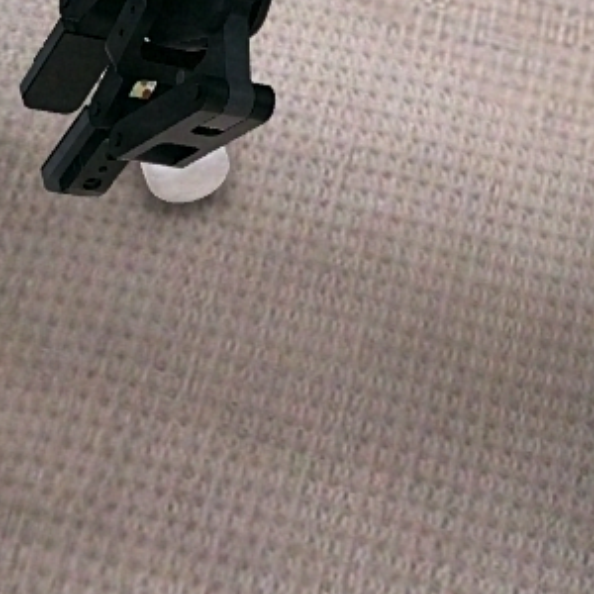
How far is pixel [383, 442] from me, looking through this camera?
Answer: About 34.6 in.
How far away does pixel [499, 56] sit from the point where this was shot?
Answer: About 39.8 in.
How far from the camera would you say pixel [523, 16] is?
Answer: About 40.5 in.
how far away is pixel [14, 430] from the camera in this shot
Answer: About 34.1 in.
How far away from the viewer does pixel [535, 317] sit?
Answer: About 36.3 in.
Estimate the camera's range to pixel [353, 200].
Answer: About 37.5 in.
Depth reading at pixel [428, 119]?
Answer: About 38.7 in.
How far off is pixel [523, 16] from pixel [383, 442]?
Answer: About 9.9 in.
